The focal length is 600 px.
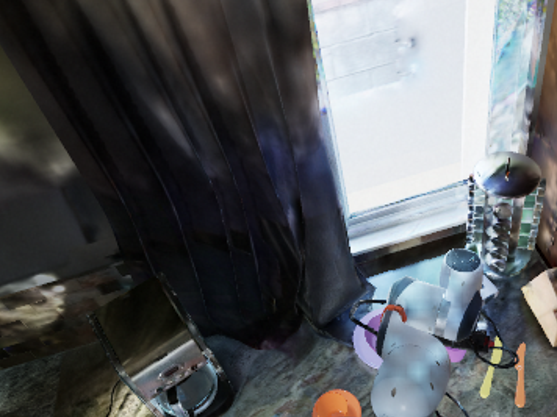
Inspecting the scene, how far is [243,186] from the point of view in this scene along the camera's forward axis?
140.0 centimetres

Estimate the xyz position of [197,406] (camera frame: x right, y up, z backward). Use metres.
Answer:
(-0.198, -0.493, -1.496)

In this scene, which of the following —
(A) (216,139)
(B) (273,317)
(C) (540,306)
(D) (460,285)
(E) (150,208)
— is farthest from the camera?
(B) (273,317)

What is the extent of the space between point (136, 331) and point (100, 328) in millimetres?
95

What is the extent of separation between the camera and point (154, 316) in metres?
1.363

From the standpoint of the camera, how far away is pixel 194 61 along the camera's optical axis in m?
1.154

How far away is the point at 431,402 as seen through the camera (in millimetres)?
869

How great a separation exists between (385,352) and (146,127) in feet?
2.142

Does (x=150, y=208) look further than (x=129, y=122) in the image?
Yes

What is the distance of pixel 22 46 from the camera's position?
1049 millimetres

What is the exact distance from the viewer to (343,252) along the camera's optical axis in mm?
1531

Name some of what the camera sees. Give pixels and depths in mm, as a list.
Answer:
- dark curtain (182,139): 1229 mm
- coffee maker (130,341): 1335 mm

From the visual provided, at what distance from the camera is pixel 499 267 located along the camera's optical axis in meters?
1.590

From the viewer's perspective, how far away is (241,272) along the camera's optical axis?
1.574m

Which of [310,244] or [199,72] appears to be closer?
[199,72]

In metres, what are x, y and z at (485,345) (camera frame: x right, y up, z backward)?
(0.436, -0.290, -1.226)

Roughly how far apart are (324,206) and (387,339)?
1.586 feet

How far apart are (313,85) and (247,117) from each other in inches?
5.90
